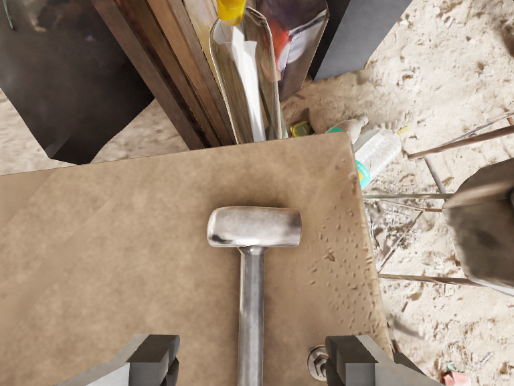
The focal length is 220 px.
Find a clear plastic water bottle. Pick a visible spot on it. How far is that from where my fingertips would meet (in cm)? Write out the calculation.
Where the fingertips would meet: at (252, 353), depth ≈ 7.9 cm
Clear plastic water bottle: at (371, 162), depth ≈ 49.4 cm
Ahead = object depth - fingertip depth = 49.4 - 7.9 = 41.5 cm
Right of the fingertips ≈ 26.3 cm
Down from the fingertips ≈ -12.8 cm
Distance = √(ahead² + right² + down²) = √(41.5² + 26.3² + (-12.8)²) = 50.8 cm
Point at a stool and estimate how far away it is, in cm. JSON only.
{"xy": [455, 145], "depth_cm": 44.3}
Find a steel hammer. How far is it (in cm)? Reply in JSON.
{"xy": [231, 220], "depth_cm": 17.6}
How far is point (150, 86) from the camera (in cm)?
37.4
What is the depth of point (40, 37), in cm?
39.0
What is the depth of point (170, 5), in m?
0.279
